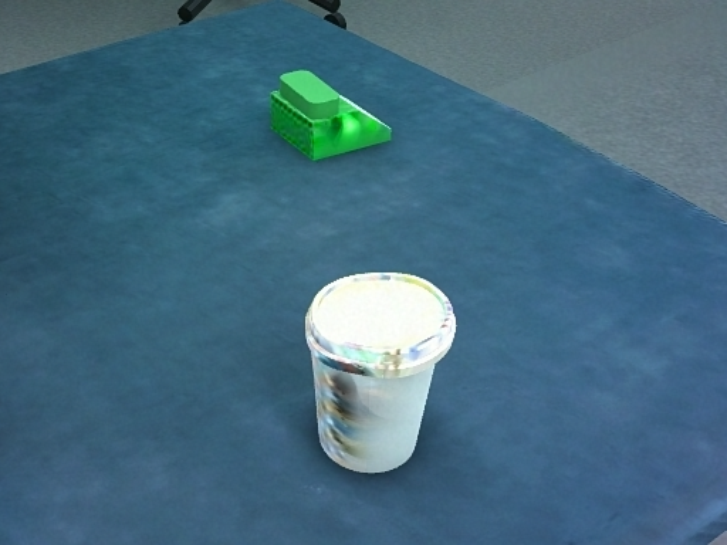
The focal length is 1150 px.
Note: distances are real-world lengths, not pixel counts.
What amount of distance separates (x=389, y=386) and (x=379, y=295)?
2.15 inches

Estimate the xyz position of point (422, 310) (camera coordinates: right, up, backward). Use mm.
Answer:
(31, -20, -612)

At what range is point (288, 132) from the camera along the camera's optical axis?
0.943 meters

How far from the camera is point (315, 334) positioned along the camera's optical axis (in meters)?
0.595

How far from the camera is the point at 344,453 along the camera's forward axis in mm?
635

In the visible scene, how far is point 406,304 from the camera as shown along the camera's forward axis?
24.27 inches

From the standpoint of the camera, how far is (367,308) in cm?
61.3

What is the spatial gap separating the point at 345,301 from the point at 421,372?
0.057 m

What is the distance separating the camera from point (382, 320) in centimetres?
60.5

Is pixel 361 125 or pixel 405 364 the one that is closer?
pixel 405 364

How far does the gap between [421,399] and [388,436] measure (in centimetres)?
2.7

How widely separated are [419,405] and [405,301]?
5.7cm

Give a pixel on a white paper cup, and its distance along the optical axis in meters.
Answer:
(371,433), 0.618 meters

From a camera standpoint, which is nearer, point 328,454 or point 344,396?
point 344,396

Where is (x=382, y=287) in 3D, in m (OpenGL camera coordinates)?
(0.010, -0.008, -0.629)

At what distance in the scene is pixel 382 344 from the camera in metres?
0.589

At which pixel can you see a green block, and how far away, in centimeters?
(330, 121), 91.4 centimeters

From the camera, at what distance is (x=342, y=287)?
0.629 metres
